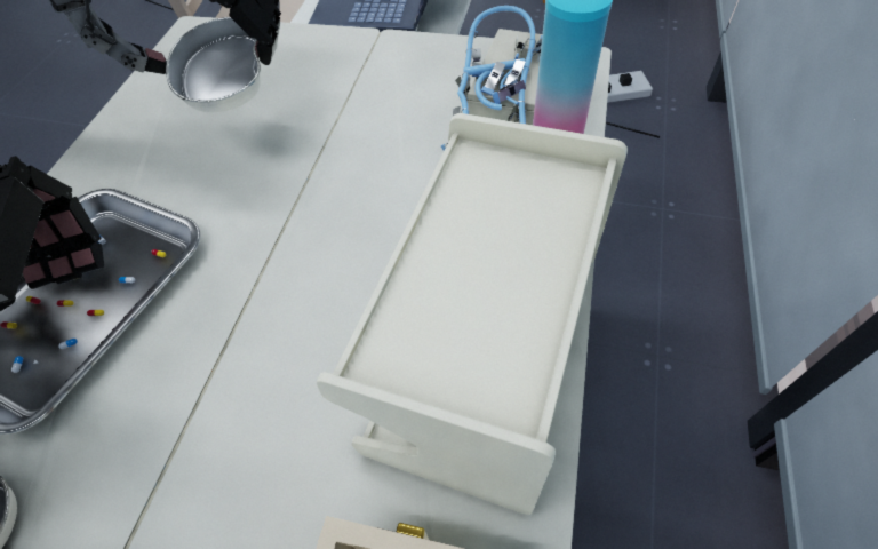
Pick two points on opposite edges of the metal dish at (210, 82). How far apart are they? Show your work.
Real span ≈ 11.4 cm
Opposite edges: (165, 72), (258, 59)
Apparent span = √((258 − 165)² + (72 − 59)²) = 94 px
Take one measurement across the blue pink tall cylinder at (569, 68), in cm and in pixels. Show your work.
Real span ≈ 6.6 cm
Opposite edges: (539, 64), (596, 72)
Apparent span = √((596 − 539)² + (72 − 64)²) = 58 px
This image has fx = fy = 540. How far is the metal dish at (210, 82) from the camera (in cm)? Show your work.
Depth = focal length × real span / apparent span = 540 × 11.4 / 94 = 65.5 cm
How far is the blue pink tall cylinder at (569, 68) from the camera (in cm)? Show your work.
Depth = focal length × real span / apparent span = 540 × 6.6 / 58 = 61.4 cm
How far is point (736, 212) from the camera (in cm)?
160.1
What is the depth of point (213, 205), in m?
0.737
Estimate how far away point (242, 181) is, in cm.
76.1
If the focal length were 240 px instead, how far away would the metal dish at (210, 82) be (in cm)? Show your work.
Depth = focal length × real span / apparent span = 240 × 11.4 / 94 = 29.1 cm
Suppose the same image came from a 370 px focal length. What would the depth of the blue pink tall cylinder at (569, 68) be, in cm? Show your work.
Depth = focal length × real span / apparent span = 370 × 6.6 / 58 = 42.1 cm
